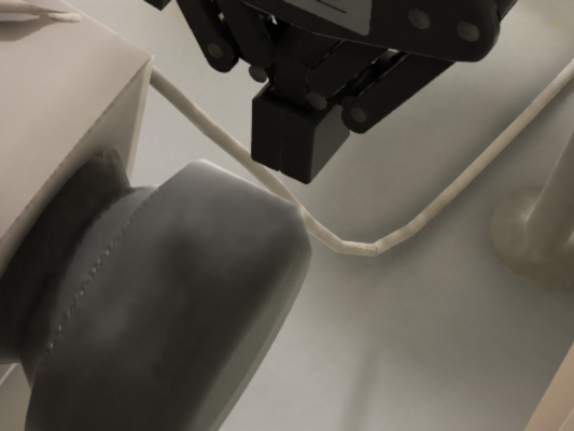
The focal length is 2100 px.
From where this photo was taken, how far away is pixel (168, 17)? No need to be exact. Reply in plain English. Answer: 0.76 metres or so.
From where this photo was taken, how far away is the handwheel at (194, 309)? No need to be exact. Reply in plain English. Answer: 0.45 metres or so.
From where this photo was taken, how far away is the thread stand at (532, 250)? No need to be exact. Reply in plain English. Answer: 0.73 metres or so.
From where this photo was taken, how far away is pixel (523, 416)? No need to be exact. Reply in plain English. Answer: 0.70 metres or so.
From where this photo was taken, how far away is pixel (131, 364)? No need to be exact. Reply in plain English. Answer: 0.45 metres or so.
